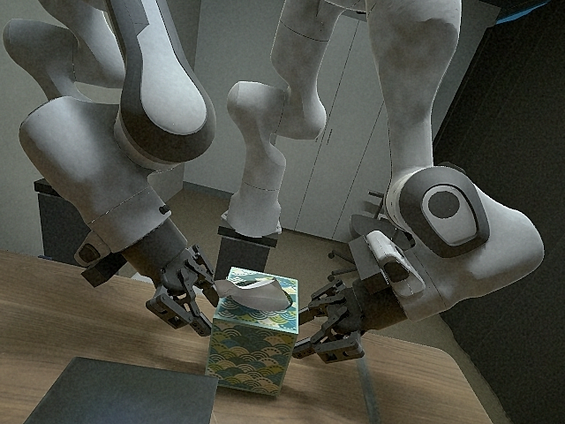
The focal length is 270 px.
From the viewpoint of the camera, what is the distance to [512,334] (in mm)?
1589

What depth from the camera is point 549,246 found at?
1.51 metres

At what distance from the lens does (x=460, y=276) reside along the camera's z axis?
328 mm

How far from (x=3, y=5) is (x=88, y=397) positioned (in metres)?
1.34

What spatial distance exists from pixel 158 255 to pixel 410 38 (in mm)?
406

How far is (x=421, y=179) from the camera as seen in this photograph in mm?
332

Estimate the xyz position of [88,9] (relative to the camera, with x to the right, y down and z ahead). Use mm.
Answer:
(-393, -411, 555)

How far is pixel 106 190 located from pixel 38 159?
0.07 meters

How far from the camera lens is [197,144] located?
30.4 centimetres

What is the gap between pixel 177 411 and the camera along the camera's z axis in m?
0.28

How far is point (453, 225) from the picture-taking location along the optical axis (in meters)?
0.31

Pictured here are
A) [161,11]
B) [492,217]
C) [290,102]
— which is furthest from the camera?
[290,102]

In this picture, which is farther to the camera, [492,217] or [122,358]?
[122,358]

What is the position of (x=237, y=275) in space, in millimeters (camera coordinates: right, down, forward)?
(-70, 99, 430)

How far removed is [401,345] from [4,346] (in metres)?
0.66

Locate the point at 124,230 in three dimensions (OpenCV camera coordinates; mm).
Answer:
(-188, 23, 325)

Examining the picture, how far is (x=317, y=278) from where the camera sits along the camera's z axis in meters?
2.24

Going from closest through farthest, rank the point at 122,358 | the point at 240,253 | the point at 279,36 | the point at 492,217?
the point at 492,217
the point at 122,358
the point at 279,36
the point at 240,253

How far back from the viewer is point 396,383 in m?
0.48

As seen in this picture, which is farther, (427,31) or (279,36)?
(279,36)

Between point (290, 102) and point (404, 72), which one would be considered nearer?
point (404, 72)

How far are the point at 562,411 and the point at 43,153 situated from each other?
2090mm

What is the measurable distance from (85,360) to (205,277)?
0.17 m
